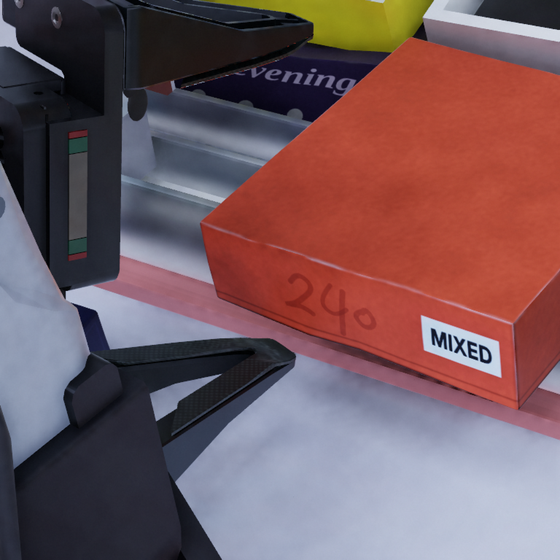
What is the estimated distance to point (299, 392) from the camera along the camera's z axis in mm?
537

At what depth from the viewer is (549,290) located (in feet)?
1.487

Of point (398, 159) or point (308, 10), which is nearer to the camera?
point (398, 159)

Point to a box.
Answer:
(342, 255)

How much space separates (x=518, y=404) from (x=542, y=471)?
0.156ft

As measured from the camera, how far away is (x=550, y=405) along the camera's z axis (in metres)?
0.509

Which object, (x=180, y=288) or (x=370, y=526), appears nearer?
(x=370, y=526)

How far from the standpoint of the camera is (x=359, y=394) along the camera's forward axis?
0.533m

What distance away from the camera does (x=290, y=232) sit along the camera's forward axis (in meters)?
0.483

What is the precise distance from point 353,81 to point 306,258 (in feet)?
0.396

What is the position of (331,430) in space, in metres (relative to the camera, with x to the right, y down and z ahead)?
(0.016, 0.047, 0.522)

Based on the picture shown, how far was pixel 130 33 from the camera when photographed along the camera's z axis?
39.4 centimetres

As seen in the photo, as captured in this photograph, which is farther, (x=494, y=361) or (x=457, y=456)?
(x=457, y=456)

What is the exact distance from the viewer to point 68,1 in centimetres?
40.1

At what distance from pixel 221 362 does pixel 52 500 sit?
20.0 centimetres

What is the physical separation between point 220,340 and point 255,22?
10.5 centimetres

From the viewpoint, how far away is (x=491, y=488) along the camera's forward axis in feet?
1.625

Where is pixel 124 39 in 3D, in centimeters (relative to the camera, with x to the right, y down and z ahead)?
(-3.7, -5.7, 39.3)
